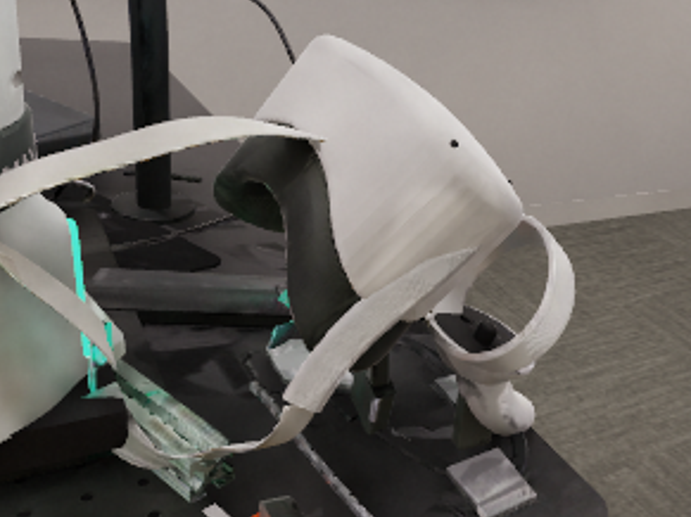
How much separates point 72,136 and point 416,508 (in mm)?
606

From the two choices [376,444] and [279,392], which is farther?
[279,392]

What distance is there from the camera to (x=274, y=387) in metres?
0.562

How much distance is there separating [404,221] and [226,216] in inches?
18.07

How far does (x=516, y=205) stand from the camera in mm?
378

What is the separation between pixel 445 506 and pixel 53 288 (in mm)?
231

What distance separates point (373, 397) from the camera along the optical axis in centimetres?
50.0

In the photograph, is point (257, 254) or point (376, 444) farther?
point (257, 254)

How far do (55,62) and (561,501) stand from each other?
1024 mm

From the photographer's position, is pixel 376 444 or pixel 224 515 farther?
pixel 376 444

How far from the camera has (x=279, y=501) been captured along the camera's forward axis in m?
0.409

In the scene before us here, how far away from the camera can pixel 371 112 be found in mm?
386

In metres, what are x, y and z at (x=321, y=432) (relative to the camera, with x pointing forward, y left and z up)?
(0.520, 0.009, -0.108)

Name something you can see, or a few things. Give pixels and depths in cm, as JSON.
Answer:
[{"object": "vr controller", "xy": [495, 364], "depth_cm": 42.7}, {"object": "vr headset", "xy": [397, 233], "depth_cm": 36.1}]

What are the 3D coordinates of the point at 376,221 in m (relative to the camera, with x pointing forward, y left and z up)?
(0.362, -0.016, 0.017)

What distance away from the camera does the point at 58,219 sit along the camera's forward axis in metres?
0.442

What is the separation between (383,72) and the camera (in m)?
0.395

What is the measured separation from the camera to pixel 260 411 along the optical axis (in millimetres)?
539
